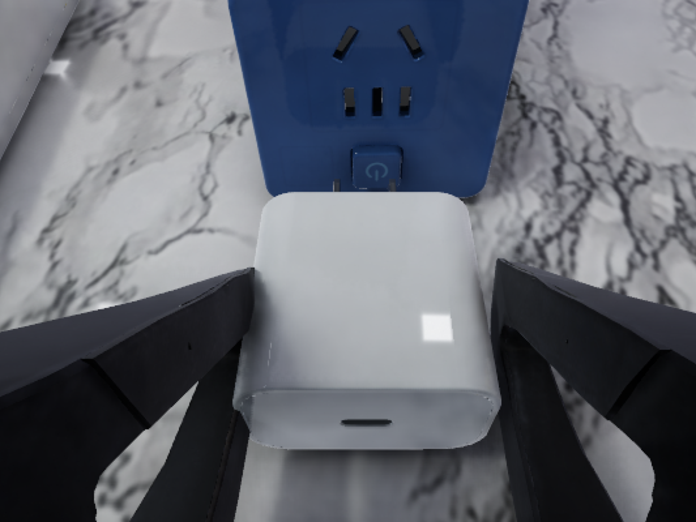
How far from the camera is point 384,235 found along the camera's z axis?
0.097 m

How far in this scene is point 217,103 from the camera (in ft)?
0.585

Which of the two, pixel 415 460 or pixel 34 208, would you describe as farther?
pixel 34 208

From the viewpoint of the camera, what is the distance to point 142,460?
4.25 inches

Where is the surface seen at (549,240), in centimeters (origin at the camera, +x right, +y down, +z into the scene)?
(5.3, -0.5, 13.9)

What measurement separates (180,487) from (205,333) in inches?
1.03

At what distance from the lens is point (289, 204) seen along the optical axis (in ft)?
0.336

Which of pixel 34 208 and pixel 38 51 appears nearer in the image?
pixel 34 208

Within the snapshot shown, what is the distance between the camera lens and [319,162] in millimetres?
135

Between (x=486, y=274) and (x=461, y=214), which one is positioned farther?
(x=486, y=274)

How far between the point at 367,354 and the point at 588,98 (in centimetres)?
13.8

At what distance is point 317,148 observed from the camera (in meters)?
0.131

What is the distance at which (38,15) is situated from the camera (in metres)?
0.189

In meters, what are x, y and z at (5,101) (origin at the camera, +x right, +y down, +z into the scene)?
(-0.106, -0.050, 0.167)

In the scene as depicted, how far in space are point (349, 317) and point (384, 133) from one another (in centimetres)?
5.8

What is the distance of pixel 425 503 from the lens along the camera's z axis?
0.101m

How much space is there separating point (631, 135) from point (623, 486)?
10.9 centimetres

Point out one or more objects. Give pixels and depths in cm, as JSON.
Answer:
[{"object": "white plug adapter", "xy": [338, 359], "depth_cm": 8.2}]
